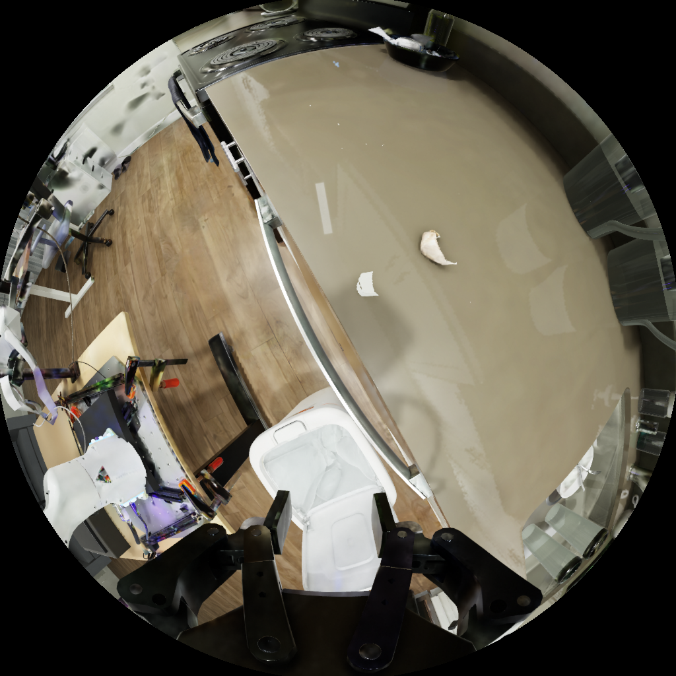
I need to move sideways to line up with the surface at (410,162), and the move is 93 mm right.
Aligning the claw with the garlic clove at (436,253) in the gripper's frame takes 97 mm right and 186 mm up.
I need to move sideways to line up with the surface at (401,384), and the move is 63 mm right.
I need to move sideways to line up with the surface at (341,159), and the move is 8 mm right.
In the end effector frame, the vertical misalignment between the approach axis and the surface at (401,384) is 63 mm up.
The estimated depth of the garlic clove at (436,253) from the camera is 202 mm.
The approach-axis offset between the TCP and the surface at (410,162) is 82 mm.
